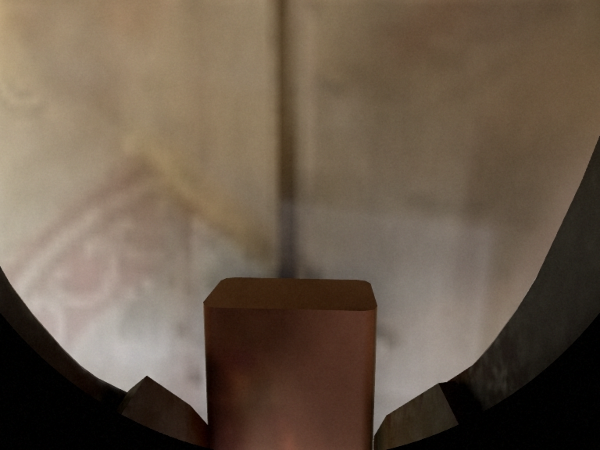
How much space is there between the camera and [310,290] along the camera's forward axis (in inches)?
4.11

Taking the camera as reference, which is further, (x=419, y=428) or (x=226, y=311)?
(x=226, y=311)

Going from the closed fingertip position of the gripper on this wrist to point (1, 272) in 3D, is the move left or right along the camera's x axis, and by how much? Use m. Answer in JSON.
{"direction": "left", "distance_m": 0.022}

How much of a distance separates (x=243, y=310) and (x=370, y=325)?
0.026 metres

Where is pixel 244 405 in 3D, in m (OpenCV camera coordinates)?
(-0.012, 0.038, 0.097)

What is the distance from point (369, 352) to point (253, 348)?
2.3 cm

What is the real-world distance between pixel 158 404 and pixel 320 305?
0.039m

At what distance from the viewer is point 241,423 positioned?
9.7 centimetres

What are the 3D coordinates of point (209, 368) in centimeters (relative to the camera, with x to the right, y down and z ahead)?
(-1.9, 3.0, 9.6)

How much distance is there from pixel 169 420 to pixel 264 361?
2.7 cm

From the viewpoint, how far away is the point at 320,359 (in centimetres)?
9.4

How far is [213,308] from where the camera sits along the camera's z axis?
0.093m

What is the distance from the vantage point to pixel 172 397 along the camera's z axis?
0.235ft

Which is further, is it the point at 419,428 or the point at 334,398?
the point at 334,398

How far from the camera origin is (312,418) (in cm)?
9.6

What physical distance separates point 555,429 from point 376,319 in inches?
3.12

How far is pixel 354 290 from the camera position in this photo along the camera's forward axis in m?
0.105

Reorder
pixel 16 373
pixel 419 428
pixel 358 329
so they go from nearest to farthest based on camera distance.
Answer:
pixel 16 373 → pixel 419 428 → pixel 358 329

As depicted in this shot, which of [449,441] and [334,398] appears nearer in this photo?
[449,441]

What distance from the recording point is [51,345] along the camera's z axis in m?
0.044

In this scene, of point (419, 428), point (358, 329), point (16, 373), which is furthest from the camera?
point (358, 329)

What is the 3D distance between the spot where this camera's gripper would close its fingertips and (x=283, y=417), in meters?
0.009

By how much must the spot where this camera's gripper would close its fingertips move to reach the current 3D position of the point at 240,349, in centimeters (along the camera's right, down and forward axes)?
(-1.0, -1.9, -1.0)

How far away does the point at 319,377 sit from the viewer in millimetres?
94

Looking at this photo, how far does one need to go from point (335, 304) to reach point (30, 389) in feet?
0.269

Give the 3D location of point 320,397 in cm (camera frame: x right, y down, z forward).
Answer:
(0.4, 3.5, 9.5)
